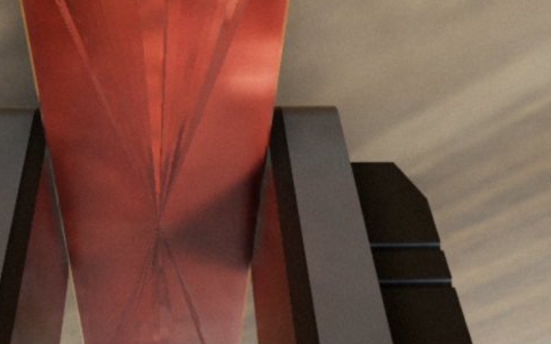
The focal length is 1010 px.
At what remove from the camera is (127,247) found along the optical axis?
99mm

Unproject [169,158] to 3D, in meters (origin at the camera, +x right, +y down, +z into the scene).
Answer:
(-0.009, -0.001, 0.086)

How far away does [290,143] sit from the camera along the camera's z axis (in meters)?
0.09

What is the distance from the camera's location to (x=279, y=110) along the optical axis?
0.298 feet

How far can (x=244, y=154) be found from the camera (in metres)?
0.09

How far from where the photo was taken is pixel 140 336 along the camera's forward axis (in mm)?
117

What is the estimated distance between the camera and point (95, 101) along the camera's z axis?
0.256 feet

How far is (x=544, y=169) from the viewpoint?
138 mm

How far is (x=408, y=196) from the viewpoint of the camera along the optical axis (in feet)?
0.29

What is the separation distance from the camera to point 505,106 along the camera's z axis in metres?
0.12

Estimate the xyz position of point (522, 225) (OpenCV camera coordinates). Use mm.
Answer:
(36, 8, 151)
